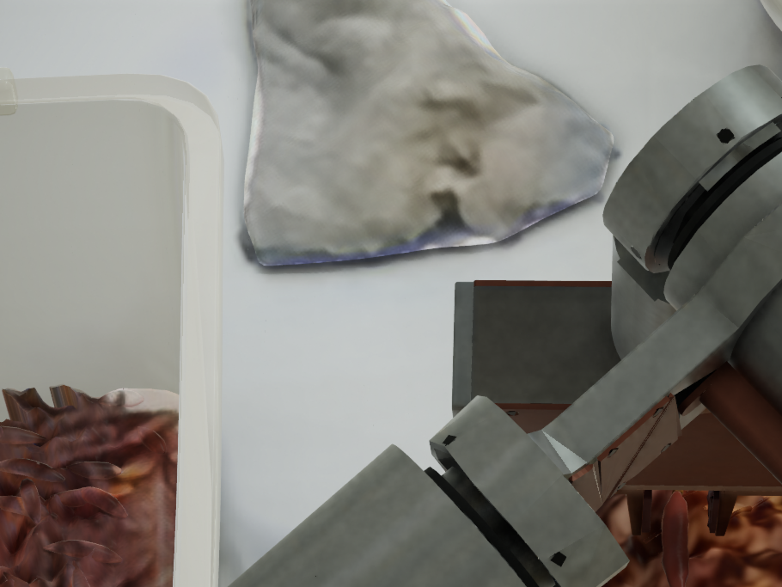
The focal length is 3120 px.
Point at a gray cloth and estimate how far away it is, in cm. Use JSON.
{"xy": [360, 115], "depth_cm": 133.4}
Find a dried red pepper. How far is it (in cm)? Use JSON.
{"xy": [675, 566], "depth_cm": 114.5}
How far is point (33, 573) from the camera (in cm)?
115.5
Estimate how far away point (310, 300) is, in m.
1.307
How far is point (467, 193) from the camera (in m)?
1.318
